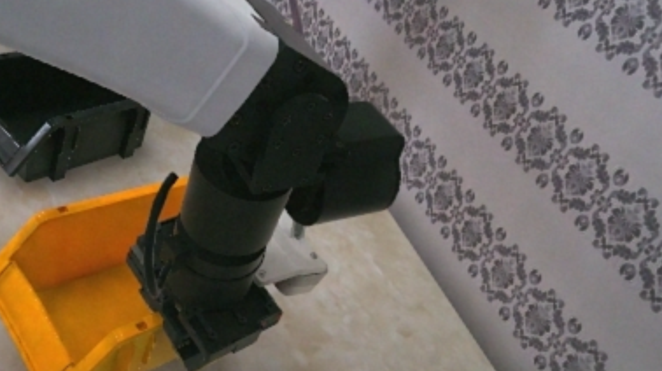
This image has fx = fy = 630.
(1) Which is the far one, point 179,221 or point 443,76?
Solution: Point 443,76.
(2) How far is point 161,76 to point 443,76?
Solution: ~56.4 cm.
(3) Point 249,91 — depth?
Solution: ~26.5 cm.
(4) Which is the closer of the two, point 645,133 or point 161,76?
Solution: Point 161,76.
(5) From the camera's point of view, is point 394,53 more than 100 cm away?
Solution: No.
